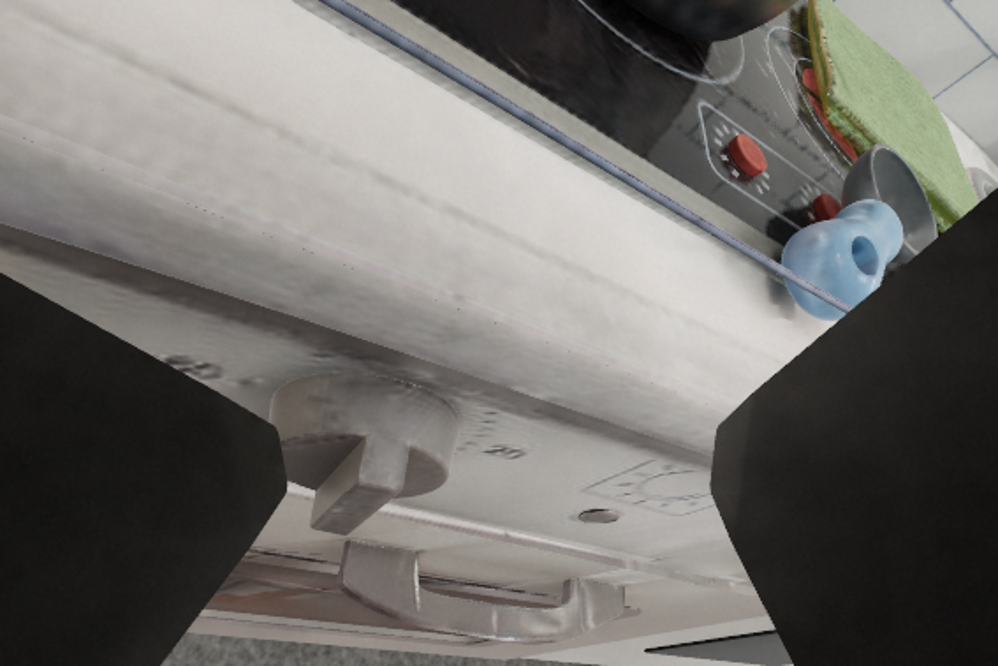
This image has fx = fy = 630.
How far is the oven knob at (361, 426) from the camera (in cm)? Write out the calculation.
Real size ≈ 2.8 cm
Edge pixels: (335, 373), (398, 498)
Apparent size = √((398 - 335)² + (498 - 373)²) = 140 px
Depth = focal length × real size / apparent size = 630 × 2.8 / 140 = 12.6 cm
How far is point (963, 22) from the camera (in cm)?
34.3
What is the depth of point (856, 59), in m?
0.27
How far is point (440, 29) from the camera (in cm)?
11.7
